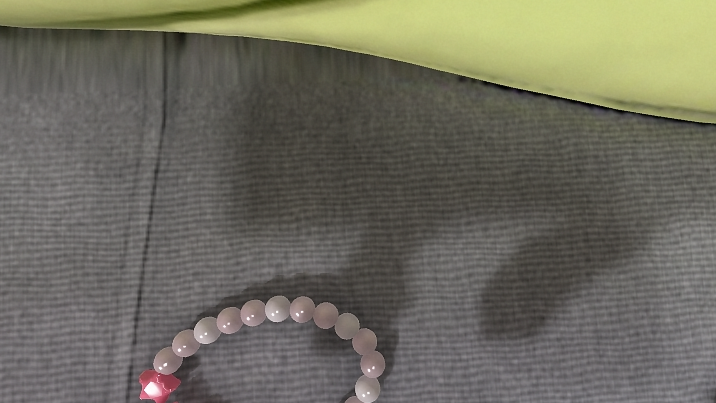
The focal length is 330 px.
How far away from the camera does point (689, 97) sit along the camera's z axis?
0.102 meters

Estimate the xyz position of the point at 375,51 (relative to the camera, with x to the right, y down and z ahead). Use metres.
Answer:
(0.006, -0.048, 0.106)

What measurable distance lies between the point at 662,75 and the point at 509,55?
0.046m

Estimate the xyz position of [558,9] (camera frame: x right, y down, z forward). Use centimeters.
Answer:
(5.6, -5.3, 9.2)

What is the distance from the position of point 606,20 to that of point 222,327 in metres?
0.137

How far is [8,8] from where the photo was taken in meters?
0.084

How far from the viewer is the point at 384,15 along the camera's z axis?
0.093 m

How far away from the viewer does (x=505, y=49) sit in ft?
0.322

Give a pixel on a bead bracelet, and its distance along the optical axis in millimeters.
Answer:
[152,381], 91 millimeters

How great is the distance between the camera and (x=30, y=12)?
8.7 centimetres

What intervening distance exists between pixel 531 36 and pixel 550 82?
0.056ft

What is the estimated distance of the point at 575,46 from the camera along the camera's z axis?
97mm

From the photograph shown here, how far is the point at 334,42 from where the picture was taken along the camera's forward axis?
10.5cm

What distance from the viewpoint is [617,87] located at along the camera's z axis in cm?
10.3

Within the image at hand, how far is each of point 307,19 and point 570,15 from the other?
74 millimetres
